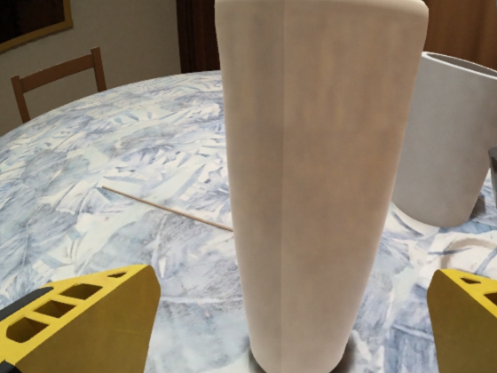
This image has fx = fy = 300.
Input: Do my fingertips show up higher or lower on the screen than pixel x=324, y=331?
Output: higher
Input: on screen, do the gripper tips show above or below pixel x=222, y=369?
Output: above
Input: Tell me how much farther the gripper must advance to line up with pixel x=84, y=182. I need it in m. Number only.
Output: 0.215
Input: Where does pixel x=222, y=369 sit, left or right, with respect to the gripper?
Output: left
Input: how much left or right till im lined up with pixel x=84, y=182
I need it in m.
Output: left by 0.268
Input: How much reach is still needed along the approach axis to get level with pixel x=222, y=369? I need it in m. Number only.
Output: 0.016
